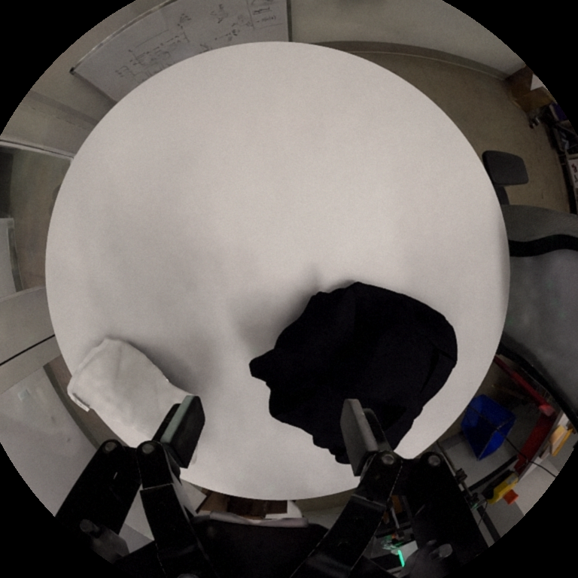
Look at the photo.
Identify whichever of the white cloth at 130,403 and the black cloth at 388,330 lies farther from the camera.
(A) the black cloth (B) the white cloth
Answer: B
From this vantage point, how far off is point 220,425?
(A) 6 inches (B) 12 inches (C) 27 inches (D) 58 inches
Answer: B
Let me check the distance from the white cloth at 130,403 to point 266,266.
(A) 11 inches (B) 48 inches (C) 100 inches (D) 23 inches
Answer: A
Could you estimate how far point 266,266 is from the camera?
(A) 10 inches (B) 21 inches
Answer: A
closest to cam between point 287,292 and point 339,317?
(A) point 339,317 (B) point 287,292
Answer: A
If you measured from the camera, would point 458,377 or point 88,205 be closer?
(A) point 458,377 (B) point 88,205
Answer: B
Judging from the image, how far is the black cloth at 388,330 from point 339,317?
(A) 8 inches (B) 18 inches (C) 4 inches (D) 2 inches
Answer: D
